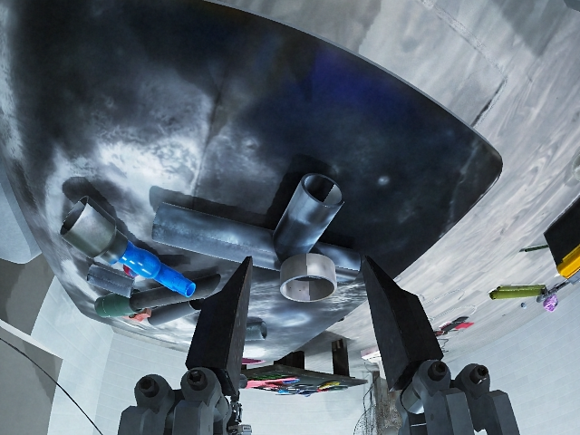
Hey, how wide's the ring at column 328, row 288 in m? 0.042 metres.
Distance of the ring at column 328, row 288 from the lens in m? 0.214 metres.
